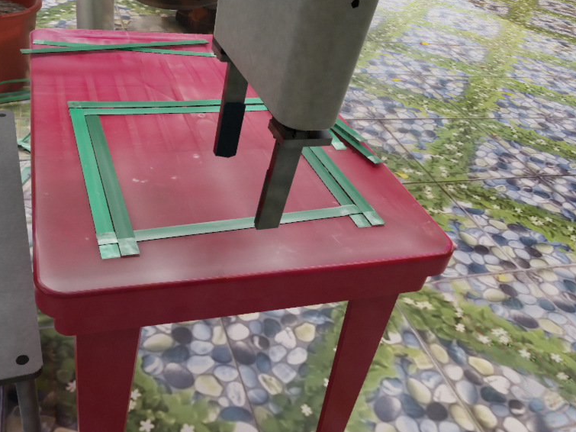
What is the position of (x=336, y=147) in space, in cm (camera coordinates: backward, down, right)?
(-67.1, -8.2, 5.8)

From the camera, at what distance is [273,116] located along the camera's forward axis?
36.1 centimetres

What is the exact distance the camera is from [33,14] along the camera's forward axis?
4.899ft

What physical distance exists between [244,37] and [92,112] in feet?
1.013

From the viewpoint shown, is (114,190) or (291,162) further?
(114,190)

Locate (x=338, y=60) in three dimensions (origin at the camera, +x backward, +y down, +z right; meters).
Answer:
(-0.330, -0.092, 0.030)

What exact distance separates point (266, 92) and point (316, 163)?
270mm

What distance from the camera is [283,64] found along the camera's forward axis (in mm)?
340

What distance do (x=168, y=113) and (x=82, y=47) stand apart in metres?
0.209

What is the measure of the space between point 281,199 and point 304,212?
132 mm

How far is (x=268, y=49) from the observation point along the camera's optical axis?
1.171 feet

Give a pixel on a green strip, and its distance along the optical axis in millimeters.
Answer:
(205,53), 834 millimeters

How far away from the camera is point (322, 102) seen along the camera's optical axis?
1.135 feet

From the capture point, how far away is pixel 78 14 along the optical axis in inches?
60.91

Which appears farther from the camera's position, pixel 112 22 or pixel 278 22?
pixel 112 22

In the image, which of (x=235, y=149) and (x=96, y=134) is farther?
(x=96, y=134)

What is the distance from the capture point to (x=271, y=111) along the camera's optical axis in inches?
14.27

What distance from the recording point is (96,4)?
1.517 meters
